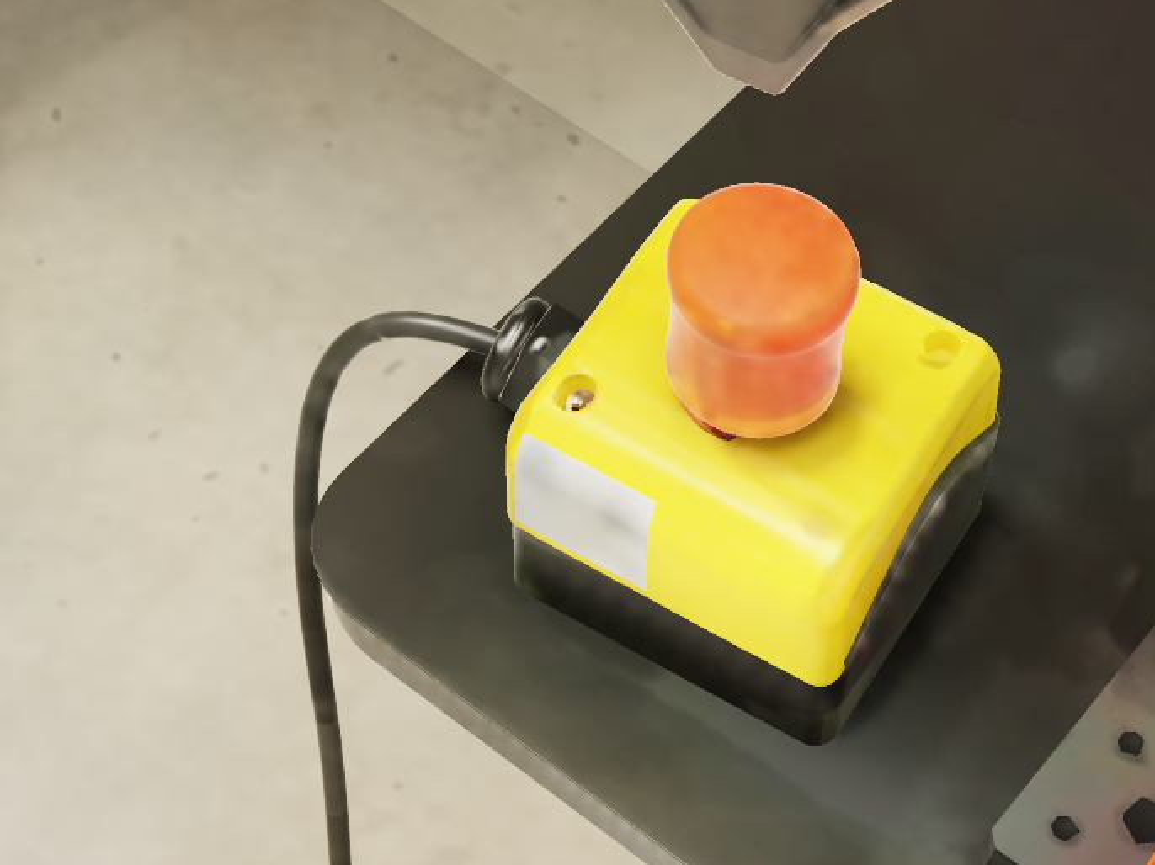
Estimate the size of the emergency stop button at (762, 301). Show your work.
Physical size ≈ 5.0 cm
Endpoints: (760, 437), (765, 183)
Size in the image = sqrt((765 - 760)^2 + (437 - 183)^2) = 254 px
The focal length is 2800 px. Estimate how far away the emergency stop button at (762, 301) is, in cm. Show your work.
Depth = focal length * physical size / size in the image = 2800 * 5.0 / 254 = 55.1 cm
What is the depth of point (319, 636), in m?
0.704
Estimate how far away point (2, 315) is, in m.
1.584
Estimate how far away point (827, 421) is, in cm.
56.2
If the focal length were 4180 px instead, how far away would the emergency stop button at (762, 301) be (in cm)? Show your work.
Depth = focal length * physical size / size in the image = 4180 * 5.0 / 254 = 82.3 cm
